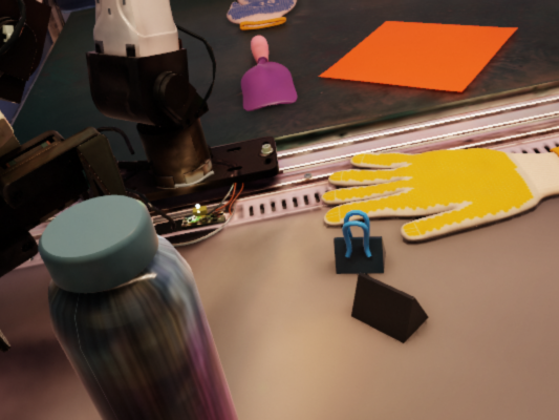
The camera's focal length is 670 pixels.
Relative to the camera, the binder clip at <372, 253> sits at a depth of 21 inches.
When the yellow glove at <411, 190> and the black triangular block at <399, 305> are compared by camera distance, the farther is the yellow glove.
Measured from the camera, the drinking bottle at <168, 363> is 13 inches away.
A straight line from the point at <543, 101> to the binder clip at <372, 253> would be 13 inches long.
From the lens, the point at <543, 101> is about 29 inches away.
When the point at <250, 22> and the purple shovel at <261, 81> are compared by distance to the camera, the closer is the purple shovel at <261, 81>.
